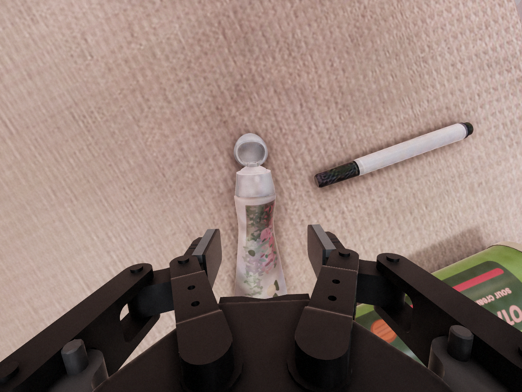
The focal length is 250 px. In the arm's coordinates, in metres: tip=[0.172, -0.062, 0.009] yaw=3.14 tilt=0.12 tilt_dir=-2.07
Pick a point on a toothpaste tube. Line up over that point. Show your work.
Toothpaste tube: at (257, 272)
Going straight down, the gripper lands at: (260, 225)
Gap right in the picture ≈ -0.005 m
Gap up in the picture ≈ -0.041 m
Picture right, in the arm's axes = (cos(yaw), sin(yaw)) = (cos(3.14), sin(3.14)) = (-1.000, 0.002)
Picture up, in the arm's axes = (-sin(yaw), cos(yaw)) = (-0.002, -1.000)
Move = gap right × picture right + gap up × picture up = -0.005 × (-1.000, 0.002) + (-0.041) × (-0.002, -1.000) = (0.005, 0.041) m
Goal = tip + move = (0.172, -0.062) + (0.005, 0.041) = (0.177, -0.021) m
Distance to move = √(0.005² + 0.041²) = 0.041 m
Lined up before the move (within 0.02 m)? 0.041 ≥ 0.02, so no
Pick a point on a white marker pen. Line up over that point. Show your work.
White marker pen: at (423, 146)
Going straight down, the gripper lands at: (260, 225)
Gap right in the picture ≈ 0.147 m
Gap up in the picture ≈ 0.055 m
Picture right, in the arm's axes = (cos(yaw), sin(yaw)) = (cos(3.14), sin(3.14)) = (-1.000, 0.002)
Picture up, in the arm's axes = (-sin(yaw), cos(yaw)) = (-0.002, -1.000)
Move = gap right × picture right + gap up × picture up = 0.147 × (-1.000, 0.002) + 0.055 × (-0.002, -1.000) = (-0.147, -0.055) m
Goal = tip + move = (0.172, -0.062) + (-0.147, -0.055) = (0.025, -0.117) m
Distance to move = √((-0.147)² + (-0.055)²) = 0.157 m
Lined up before the move (within 0.02 m)? 0.157 ≥ 0.02, so no
